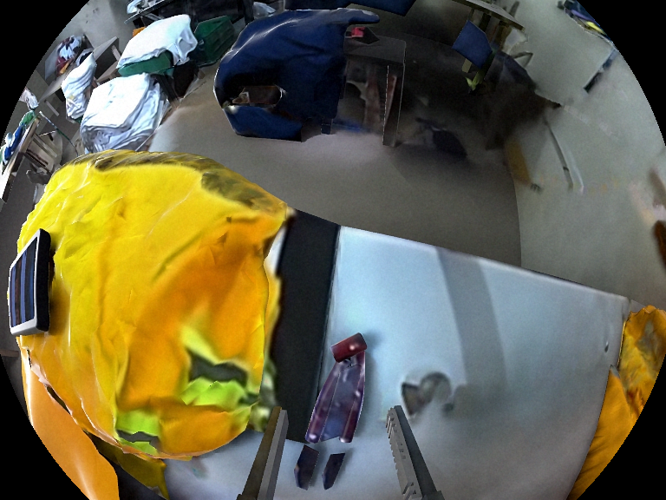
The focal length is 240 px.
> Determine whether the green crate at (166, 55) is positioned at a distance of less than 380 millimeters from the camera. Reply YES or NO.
NO
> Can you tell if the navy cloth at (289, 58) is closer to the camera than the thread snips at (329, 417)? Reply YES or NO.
NO
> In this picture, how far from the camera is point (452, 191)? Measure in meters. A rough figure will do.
1.00 meters
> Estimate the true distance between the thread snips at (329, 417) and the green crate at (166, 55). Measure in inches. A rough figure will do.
71 inches
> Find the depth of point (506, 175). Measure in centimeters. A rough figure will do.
105 centimeters
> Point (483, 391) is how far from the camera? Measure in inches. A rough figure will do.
5 inches
